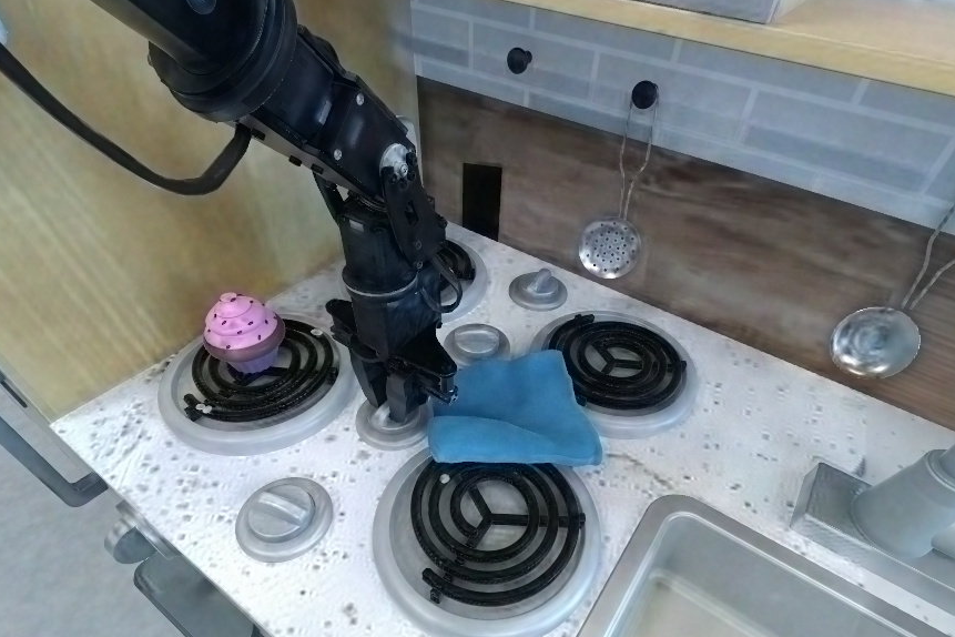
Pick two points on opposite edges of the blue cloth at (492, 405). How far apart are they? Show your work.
Physical size ≈ 10.9 cm
Edge pixels: (430, 403), (581, 408)
Size in the image = √((581 - 430)² + (408 - 403)²) = 151 px
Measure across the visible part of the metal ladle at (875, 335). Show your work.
Physical size ≈ 5.2 cm
Edge pixels: (875, 307), (875, 379)
Size in the image = 379 - 307 = 72 px
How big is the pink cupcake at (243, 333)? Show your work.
Physical size ≈ 4.4 cm
Edge pixels: (227, 361), (261, 303)
Size in the image = √((261 - 227)² + (361 - 303)²) = 67 px
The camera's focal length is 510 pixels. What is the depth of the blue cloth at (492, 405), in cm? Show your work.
Depth = focal length × physical size / size in the image = 510 × 10.9 / 151 = 36.8 cm
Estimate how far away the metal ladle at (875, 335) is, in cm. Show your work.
Depth = focal length × physical size / size in the image = 510 × 5.2 / 72 = 36.8 cm
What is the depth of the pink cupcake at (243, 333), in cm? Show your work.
Depth = focal length × physical size / size in the image = 510 × 4.4 / 67 = 33.5 cm
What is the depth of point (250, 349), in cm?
33.0
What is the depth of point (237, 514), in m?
0.30
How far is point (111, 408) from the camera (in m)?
0.35
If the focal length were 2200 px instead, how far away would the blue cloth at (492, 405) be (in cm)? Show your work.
Depth = focal length × physical size / size in the image = 2200 × 10.9 / 151 = 158.8 cm
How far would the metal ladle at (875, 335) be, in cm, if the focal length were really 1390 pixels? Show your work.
Depth = focal length × physical size / size in the image = 1390 × 5.2 / 72 = 100.4 cm
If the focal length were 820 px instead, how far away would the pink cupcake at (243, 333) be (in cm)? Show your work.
Depth = focal length × physical size / size in the image = 820 × 4.4 / 67 = 53.9 cm
